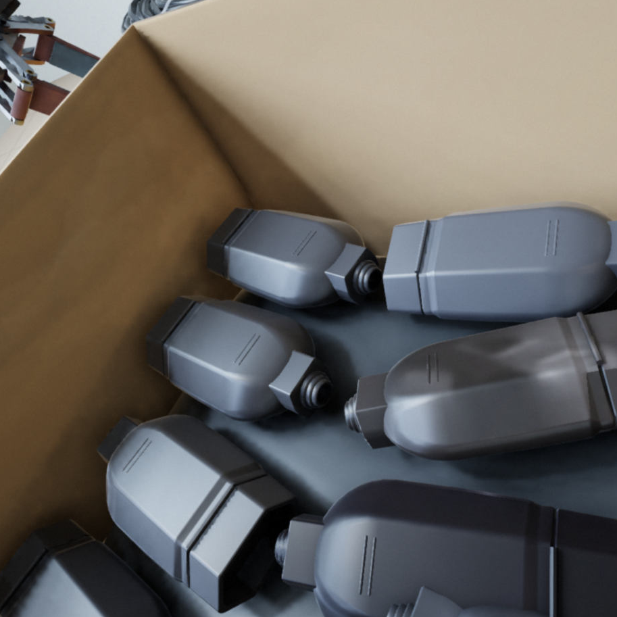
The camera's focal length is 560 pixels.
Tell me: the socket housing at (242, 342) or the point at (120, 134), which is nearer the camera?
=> Should be the socket housing at (242, 342).
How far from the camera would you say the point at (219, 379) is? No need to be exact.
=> 21 centimetres or so.
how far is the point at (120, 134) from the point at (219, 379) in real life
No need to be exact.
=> About 12 centimetres.
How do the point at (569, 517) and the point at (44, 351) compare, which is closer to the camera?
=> The point at (569, 517), by the look of it.
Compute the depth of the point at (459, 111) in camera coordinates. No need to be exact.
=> About 23 centimetres.
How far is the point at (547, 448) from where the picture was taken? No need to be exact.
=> The point at (547, 448) sits about 17 centimetres away.
